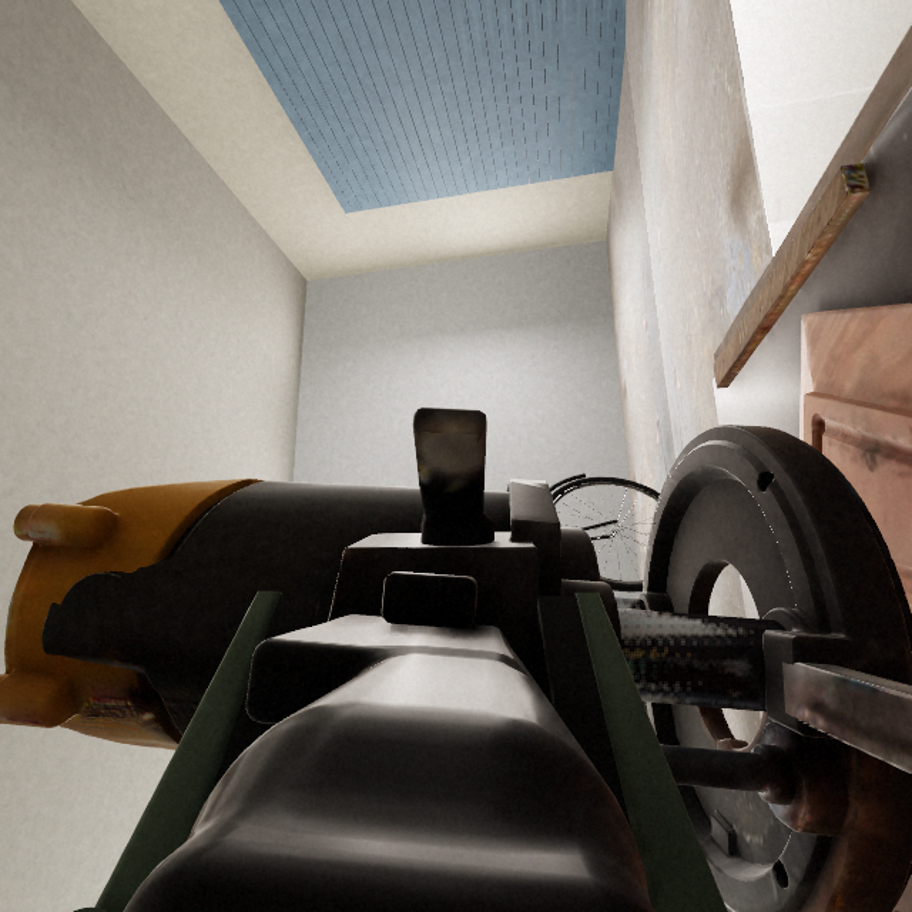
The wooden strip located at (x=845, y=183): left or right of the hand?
Right.

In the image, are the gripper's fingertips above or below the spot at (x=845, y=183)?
Below.

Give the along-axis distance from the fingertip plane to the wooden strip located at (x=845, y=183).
0.210 meters.

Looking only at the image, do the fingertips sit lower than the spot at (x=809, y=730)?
No.

